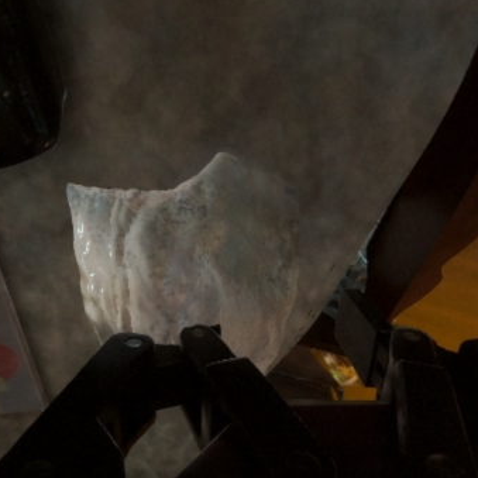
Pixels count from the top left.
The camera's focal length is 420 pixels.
Question: From the wrist cam's point of view, where is the surface at (155, 26) relative to the gripper's aim, horizontally and vertically?
(A) 5 centimeters to the right, 10 centimeters up
(B) 5 centimeters to the right, 10 centimeters down
(C) 5 centimeters to the left, 10 centimeters up
(D) 5 centimeters to the left, 10 centimeters down
Answer: C

